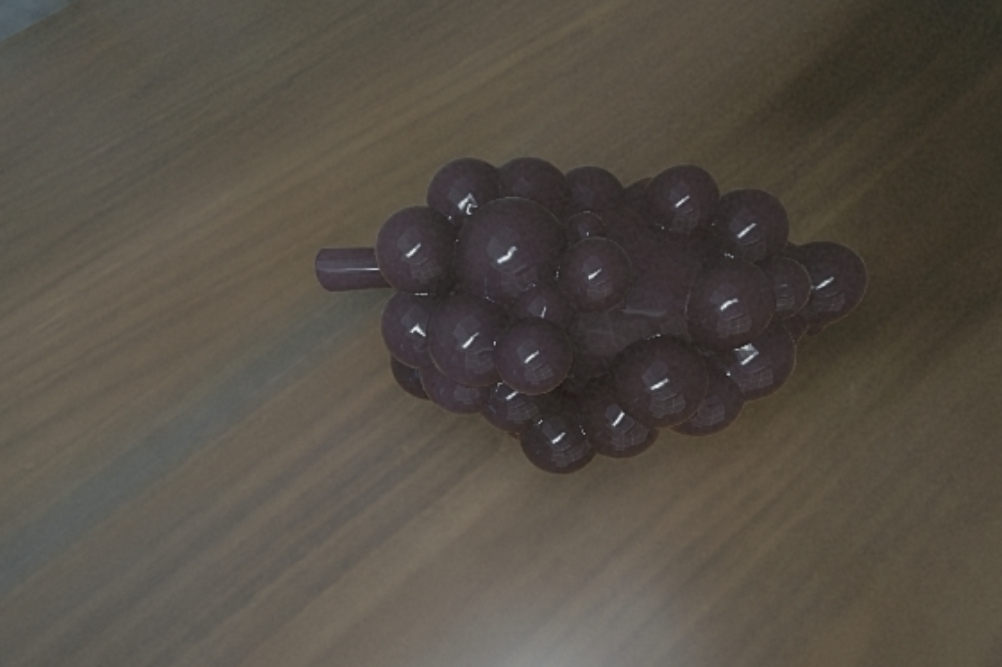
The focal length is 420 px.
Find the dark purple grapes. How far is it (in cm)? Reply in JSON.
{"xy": [657, 297], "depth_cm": 9.3}
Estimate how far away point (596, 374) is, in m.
0.109
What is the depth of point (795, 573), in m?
0.115
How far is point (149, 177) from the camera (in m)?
0.182
